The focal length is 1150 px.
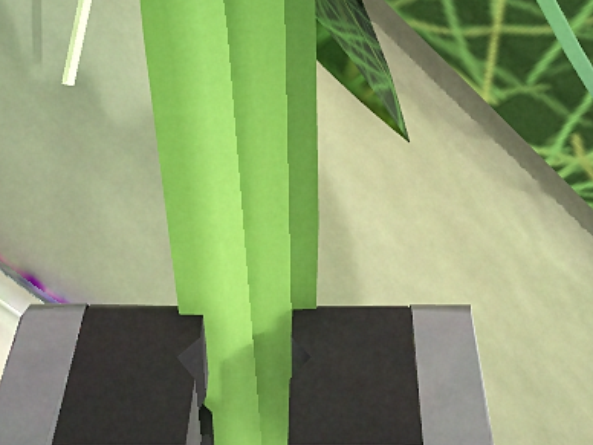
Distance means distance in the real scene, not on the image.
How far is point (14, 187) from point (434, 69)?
243 mm

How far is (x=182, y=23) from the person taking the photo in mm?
76

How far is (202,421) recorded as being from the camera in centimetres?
9.6

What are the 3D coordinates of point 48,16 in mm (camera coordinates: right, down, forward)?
(-48, -40, 224)

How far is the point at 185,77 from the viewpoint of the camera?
78mm

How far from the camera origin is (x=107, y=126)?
21.7 cm

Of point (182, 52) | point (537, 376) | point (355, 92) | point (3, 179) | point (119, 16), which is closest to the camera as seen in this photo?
point (182, 52)

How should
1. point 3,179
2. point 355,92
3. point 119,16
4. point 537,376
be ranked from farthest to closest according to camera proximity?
1. point 355,92
2. point 537,376
3. point 119,16
4. point 3,179

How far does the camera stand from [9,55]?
20.6cm

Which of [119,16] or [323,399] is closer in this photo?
[323,399]

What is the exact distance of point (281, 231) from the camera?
8.7 centimetres

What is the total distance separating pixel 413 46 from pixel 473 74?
44 mm

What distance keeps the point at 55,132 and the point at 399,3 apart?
169 millimetres

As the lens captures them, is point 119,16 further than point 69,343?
Yes

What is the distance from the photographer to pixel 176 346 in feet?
0.29

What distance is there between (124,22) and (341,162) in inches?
2.87

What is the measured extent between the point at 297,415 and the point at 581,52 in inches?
6.85

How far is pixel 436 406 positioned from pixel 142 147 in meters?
0.15

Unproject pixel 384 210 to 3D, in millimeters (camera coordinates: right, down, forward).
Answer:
(23, -3, 298)

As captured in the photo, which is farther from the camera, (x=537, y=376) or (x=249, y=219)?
(x=537, y=376)

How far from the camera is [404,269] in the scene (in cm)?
28.4

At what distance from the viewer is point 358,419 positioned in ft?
0.27

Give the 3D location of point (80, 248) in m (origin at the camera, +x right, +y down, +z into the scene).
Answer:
(-0.035, 0.004, 0.187)
